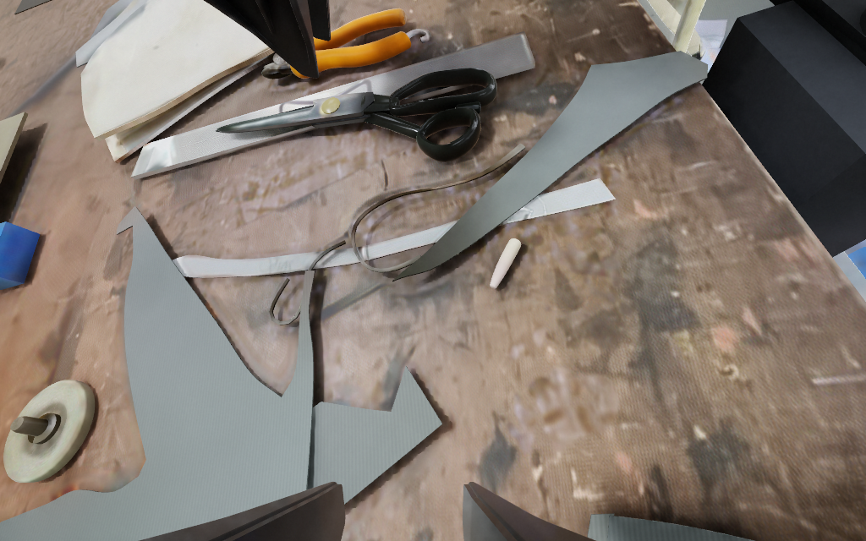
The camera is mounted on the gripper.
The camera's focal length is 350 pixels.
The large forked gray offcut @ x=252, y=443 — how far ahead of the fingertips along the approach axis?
Roughly 11.1 centimeters.
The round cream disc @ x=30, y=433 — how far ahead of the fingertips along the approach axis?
Roughly 13.4 centimeters.
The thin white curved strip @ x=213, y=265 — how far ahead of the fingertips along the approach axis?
Roughly 20.9 centimeters.
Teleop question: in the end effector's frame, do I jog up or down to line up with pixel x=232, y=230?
Up.
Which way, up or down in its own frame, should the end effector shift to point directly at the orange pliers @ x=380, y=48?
Up.
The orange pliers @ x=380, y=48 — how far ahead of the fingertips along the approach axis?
Roughly 30.6 centimeters.
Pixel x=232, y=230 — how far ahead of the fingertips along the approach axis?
Roughly 23.1 centimeters.
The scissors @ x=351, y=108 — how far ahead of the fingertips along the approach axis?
Roughly 25.8 centimeters.
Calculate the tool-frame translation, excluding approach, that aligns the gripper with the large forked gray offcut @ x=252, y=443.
Left 10.3 centimeters, then down 9.0 centimeters.
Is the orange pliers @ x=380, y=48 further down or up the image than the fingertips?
Up.
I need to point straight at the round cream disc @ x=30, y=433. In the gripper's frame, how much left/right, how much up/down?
Left 26.9 centimeters, then down 10.4 centimeters.
